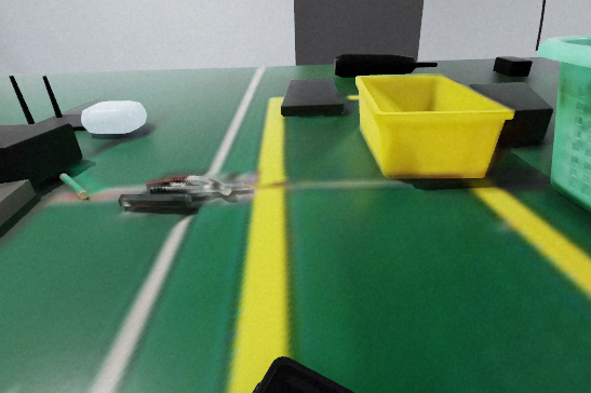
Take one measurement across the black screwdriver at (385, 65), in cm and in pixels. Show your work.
Actual size ≈ 19.7 cm
Edges: (333, 65), (437, 65)
Size in pixels = 437 - 333 = 104 px
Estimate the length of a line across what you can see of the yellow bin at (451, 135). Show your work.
Actual size ≈ 13.1 cm
Edges: (359, 125), (503, 125)
Size in pixels = 503 - 359 = 144 px
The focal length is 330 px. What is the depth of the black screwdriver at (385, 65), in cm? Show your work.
Depth = focal length · actual size / size in pixels = 330 · 19.7 / 104 = 62.5 cm
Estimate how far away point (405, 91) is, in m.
0.364
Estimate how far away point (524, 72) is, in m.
0.595
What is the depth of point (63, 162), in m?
0.291
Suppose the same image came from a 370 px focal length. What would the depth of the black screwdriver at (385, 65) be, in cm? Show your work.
Depth = focal length · actual size / size in pixels = 370 · 19.7 / 104 = 70.1 cm
